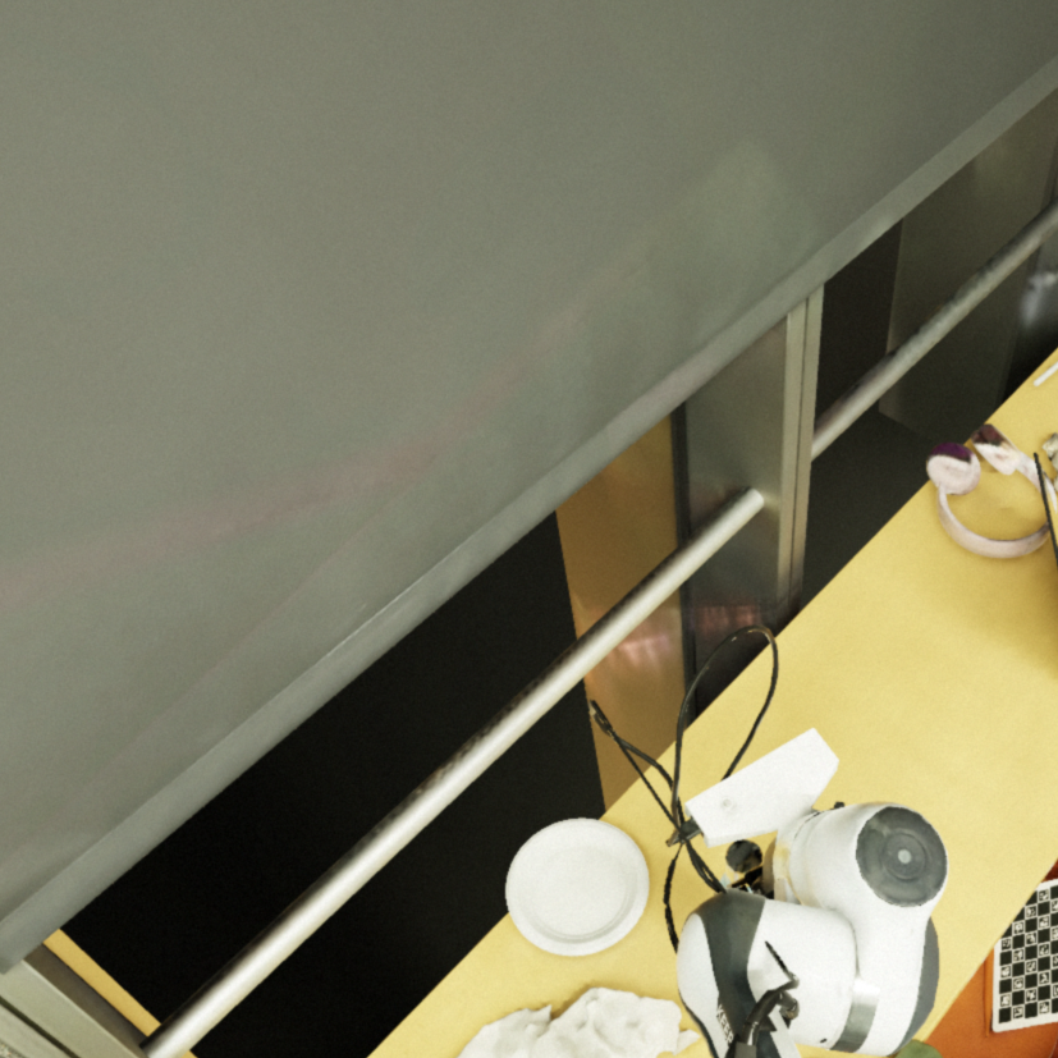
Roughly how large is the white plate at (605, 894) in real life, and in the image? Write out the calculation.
Physical size ≈ 16.8 cm
Edges: (506, 887), (648, 887)
Size in pixels = 648 − 506 = 142 px
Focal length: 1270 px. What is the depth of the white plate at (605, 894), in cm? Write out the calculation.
Distance from the camera = focal length × physical size / size in pixels = 1270 × 16.8 / 142 = 150.3 cm
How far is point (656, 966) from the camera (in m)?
1.46
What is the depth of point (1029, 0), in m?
1.44
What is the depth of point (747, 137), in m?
1.15
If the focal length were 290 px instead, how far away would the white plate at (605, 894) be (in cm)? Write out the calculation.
Distance from the camera = focal length × physical size / size in pixels = 290 × 16.8 / 142 = 34.3 cm
